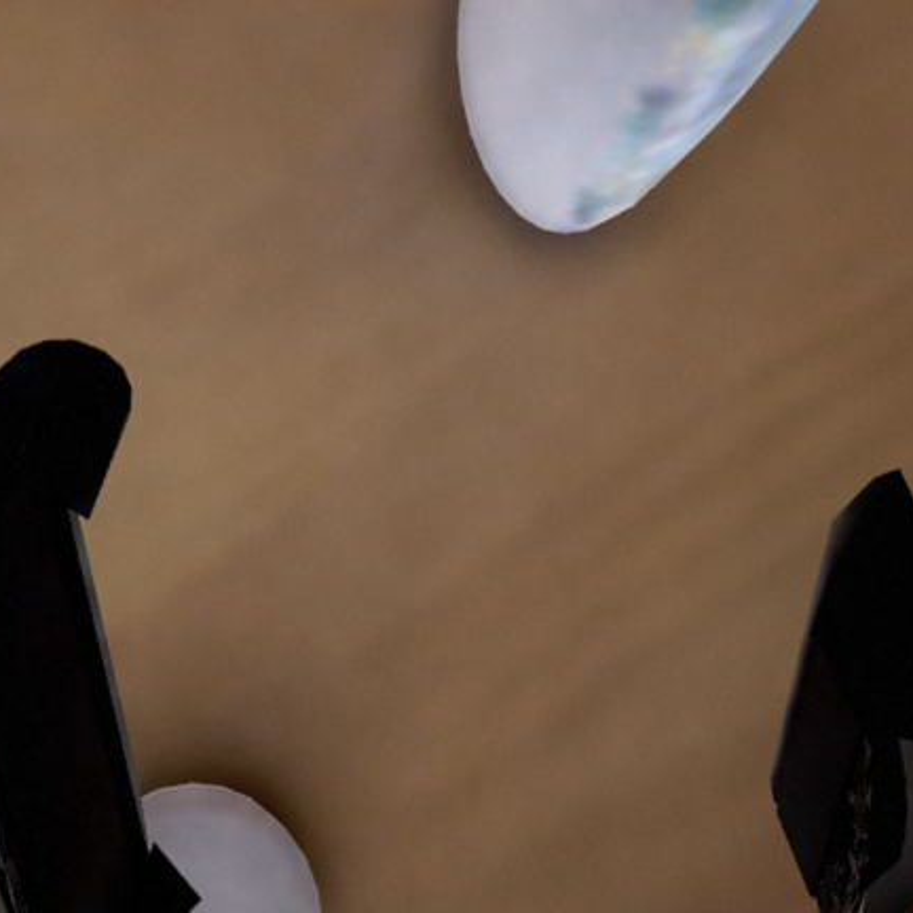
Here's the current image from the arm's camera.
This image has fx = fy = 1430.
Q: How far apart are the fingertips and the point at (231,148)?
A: 11.8 cm
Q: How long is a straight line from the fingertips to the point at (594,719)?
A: 10.0 cm
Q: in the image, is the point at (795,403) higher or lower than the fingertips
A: higher
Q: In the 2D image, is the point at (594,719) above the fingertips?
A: no
